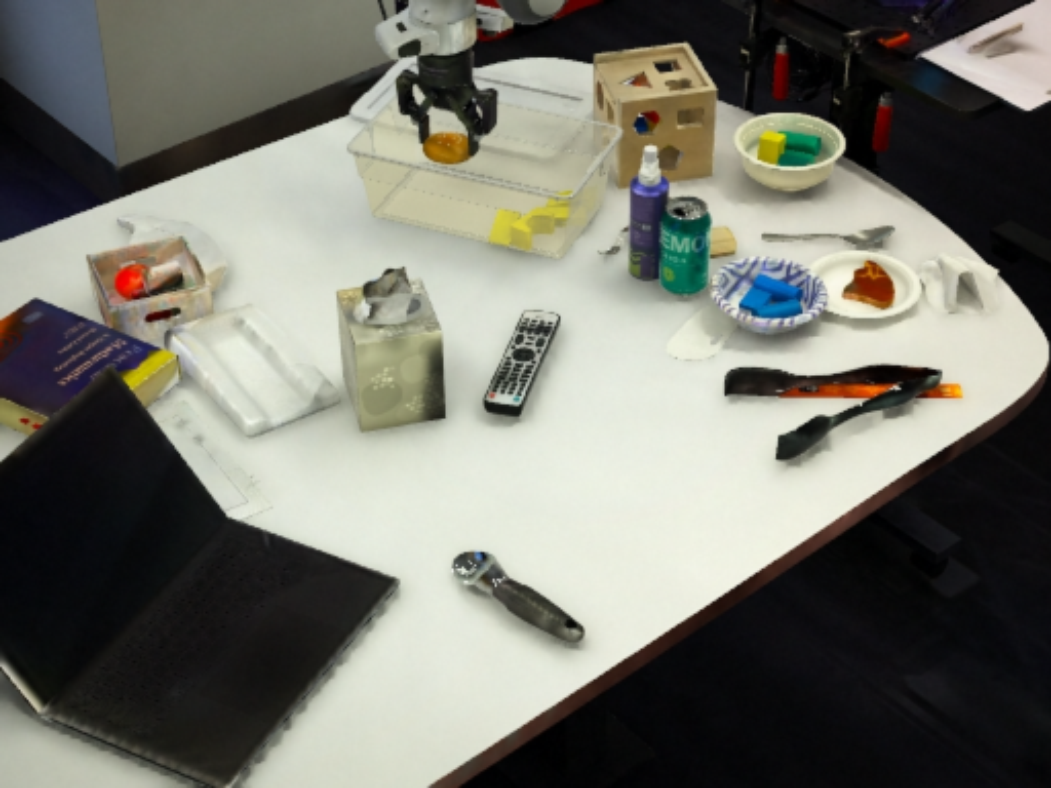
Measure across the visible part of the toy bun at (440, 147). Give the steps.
True size ≈ 6.1 cm
Opposite edges: (422, 147), (467, 147)
Size in pixels = 467 - 422 = 45 px
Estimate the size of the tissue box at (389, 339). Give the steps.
True size ≈ 18.0 cm
Opposite edges: (379, 277), (404, 424)
Size in pixels = √((404 - 379)² + (424 - 277)²) = 149 px
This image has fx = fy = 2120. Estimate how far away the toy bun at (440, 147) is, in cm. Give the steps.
Depth = focal length × true size / size in pixels = 2120 × 6.1 / 45 = 287.4 cm
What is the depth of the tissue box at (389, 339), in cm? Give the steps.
Depth = focal length × true size / size in pixels = 2120 × 18.0 / 149 = 256.1 cm
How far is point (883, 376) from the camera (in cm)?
261.1
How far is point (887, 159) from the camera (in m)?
4.470
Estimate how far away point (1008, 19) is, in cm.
304.2
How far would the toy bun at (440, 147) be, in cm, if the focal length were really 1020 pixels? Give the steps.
Depth = focal length × true size / size in pixels = 1020 × 6.1 / 45 = 138.3 cm
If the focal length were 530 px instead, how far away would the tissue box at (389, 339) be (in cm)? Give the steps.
Depth = focal length × true size / size in pixels = 530 × 18.0 / 149 = 64.0 cm
